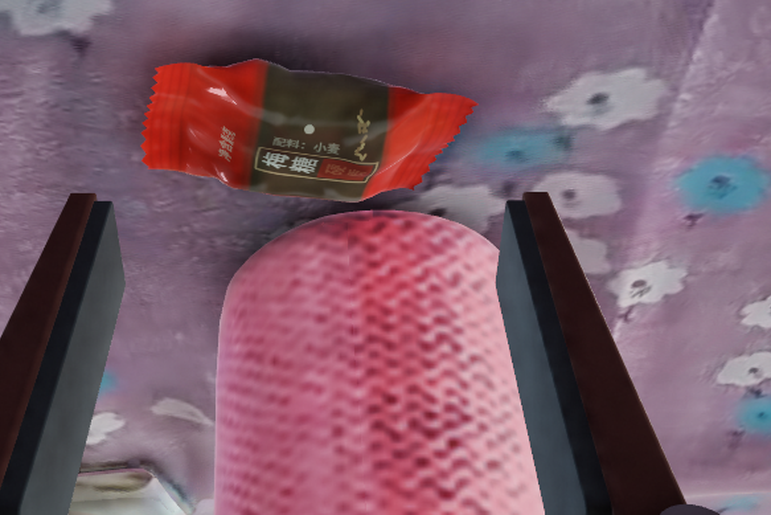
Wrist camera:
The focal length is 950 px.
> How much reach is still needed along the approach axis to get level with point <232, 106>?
0.018m.
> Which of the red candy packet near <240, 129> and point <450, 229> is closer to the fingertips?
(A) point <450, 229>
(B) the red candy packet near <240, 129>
(B) the red candy packet near <240, 129>
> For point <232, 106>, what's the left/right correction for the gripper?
Left 0.015m.
